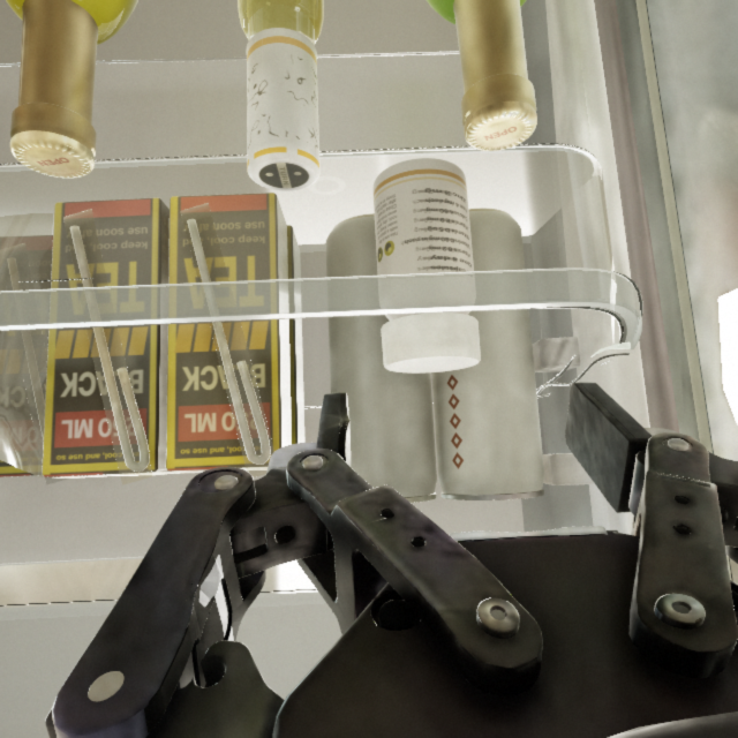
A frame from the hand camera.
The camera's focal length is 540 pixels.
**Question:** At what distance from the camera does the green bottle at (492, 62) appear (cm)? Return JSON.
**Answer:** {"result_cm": 20.8}

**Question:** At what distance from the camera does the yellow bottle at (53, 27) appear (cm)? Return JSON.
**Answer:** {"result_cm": 21.1}

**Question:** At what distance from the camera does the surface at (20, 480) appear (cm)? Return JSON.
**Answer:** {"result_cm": 32.9}

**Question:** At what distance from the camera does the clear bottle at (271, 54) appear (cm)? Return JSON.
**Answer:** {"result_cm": 20.8}

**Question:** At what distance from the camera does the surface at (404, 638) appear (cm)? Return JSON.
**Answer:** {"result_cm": 7.8}

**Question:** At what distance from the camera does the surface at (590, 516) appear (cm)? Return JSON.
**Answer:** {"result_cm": 27.9}

